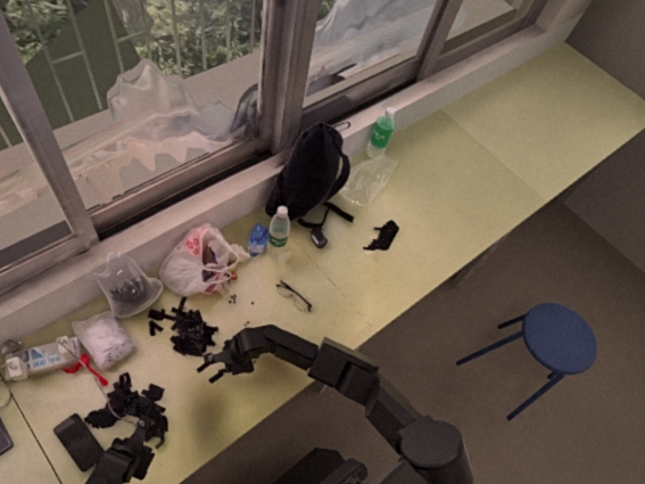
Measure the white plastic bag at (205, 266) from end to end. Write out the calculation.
True span ~ 22.2 cm
Edges: (180, 295), (227, 242)
Span in pixels = sqrt((227 - 180)**2 + (295 - 242)**2) = 71 px
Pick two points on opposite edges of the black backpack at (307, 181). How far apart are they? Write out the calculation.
True span ~ 33.4 cm
Edges: (304, 131), (310, 227)
Span in pixels = sqrt((310 - 304)**2 + (227 - 131)**2) = 96 px
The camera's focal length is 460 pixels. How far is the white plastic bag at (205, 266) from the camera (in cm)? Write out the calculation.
Distance from the camera = focal length * true span / span in pixels = 460 * 22.2 / 71 = 143.8 cm
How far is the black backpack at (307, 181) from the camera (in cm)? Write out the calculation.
Distance from the camera = focal length * true span / span in pixels = 460 * 33.4 / 96 = 160.0 cm
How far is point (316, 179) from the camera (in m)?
1.540
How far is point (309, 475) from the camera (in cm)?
177.4
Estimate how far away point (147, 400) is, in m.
1.323
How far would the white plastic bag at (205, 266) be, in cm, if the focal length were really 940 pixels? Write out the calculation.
Distance from the camera = focal length * true span / span in pixels = 940 * 22.2 / 71 = 293.9 cm
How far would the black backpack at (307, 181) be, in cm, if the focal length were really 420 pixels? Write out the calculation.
Distance from the camera = focal length * true span / span in pixels = 420 * 33.4 / 96 = 146.1 cm
